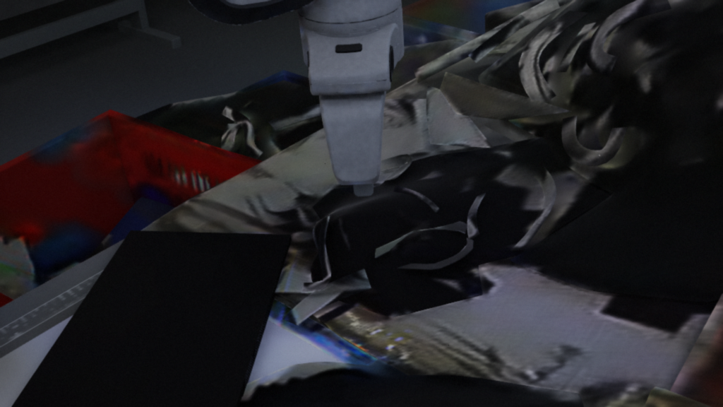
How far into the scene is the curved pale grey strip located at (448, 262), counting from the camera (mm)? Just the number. 759
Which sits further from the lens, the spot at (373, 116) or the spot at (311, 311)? spot at (311, 311)
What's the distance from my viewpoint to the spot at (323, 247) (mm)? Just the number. 786
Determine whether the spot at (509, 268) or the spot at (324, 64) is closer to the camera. spot at (324, 64)
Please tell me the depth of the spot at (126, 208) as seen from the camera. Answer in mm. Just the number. 1541
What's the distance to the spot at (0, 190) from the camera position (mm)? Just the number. 1338
